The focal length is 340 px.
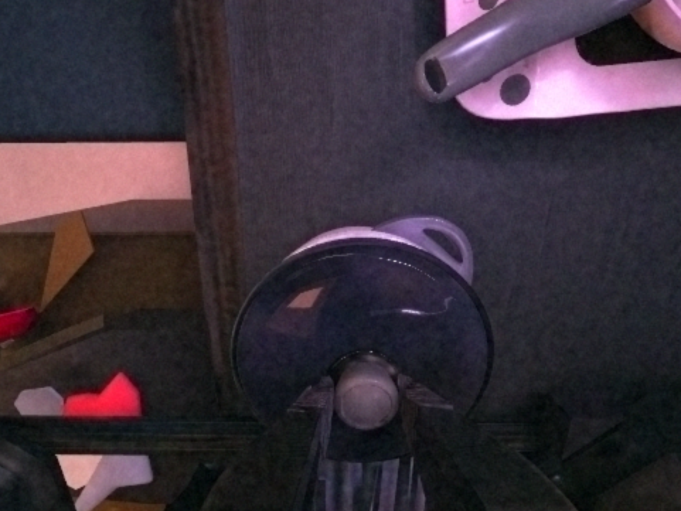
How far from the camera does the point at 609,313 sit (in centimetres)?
23.5

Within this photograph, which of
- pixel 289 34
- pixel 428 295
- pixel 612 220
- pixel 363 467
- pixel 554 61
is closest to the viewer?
pixel 428 295

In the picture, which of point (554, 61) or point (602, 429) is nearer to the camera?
point (554, 61)

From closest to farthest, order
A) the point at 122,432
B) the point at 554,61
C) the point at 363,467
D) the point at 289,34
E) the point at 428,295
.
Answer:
the point at 428,295
the point at 554,61
the point at 289,34
the point at 122,432
the point at 363,467

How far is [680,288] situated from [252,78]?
30.6cm

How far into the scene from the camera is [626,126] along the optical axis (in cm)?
20.5

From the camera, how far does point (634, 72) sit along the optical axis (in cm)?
16.6

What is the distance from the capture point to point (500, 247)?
0.733 ft

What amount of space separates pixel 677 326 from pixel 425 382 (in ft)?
0.726

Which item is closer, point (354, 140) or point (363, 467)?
point (354, 140)

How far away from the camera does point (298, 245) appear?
8.81 inches

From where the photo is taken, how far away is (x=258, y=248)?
0.224 m

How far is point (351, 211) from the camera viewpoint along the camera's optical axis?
21.8 cm

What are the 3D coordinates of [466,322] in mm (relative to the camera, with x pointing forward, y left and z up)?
(141, -52, -29)

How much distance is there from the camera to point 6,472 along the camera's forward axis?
0.239m

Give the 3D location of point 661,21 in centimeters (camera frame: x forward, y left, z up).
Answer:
(13.9, -12.5, 9.0)

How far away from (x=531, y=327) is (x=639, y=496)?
120 mm

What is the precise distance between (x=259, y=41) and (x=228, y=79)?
26 mm

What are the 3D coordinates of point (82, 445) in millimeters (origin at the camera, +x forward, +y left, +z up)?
(249, 193, -143)

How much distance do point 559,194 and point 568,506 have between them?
0.194 meters

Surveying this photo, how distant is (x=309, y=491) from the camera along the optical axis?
0.350 ft

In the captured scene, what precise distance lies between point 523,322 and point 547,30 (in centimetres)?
17.4
